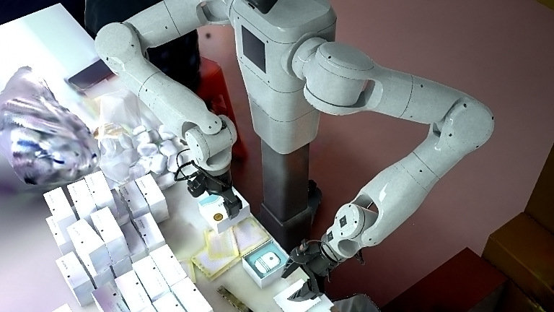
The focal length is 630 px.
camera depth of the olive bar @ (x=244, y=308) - 1.5 meters.
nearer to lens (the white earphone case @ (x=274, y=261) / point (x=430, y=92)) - Point (x=430, y=92).
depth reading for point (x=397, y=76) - 1.3 meters.
